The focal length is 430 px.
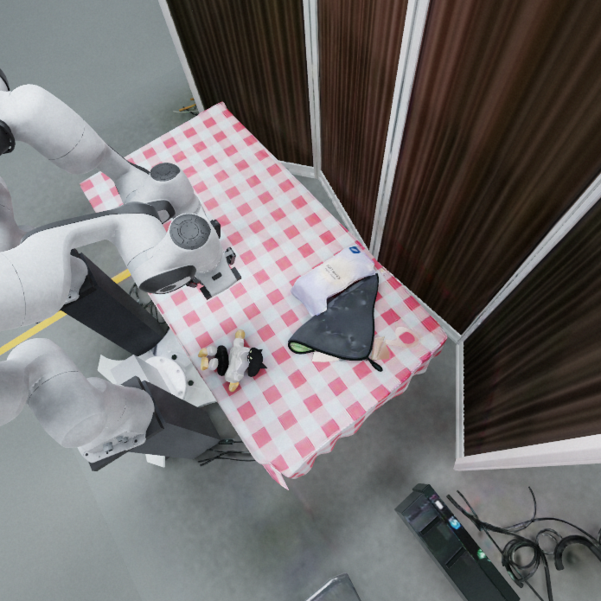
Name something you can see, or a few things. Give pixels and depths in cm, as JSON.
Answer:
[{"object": "dark grey cloth", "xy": [335, 330], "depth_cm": 122.8}, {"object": "light purple package", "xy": [312, 284], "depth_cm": 123.5}]

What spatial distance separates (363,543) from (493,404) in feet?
2.42

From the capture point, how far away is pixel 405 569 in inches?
62.07

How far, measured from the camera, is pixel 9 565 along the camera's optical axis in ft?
5.47

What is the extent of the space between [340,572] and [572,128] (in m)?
1.59

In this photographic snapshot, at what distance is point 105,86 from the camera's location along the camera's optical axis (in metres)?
2.62

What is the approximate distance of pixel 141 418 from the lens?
1117 mm

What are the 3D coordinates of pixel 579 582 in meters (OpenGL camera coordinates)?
(1.001, -1.012, -1.527)

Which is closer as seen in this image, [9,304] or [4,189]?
[9,304]

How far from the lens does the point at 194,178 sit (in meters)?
1.48

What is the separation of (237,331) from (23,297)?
679 millimetres

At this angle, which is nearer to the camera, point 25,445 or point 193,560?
point 193,560

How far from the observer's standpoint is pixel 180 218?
0.77 meters

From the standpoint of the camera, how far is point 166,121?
97.95 inches

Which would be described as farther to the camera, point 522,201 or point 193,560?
point 193,560

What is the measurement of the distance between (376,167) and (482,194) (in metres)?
0.44

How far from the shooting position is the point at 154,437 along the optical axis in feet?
4.04

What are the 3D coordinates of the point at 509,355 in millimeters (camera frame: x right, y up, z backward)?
(628, -167, -1291)
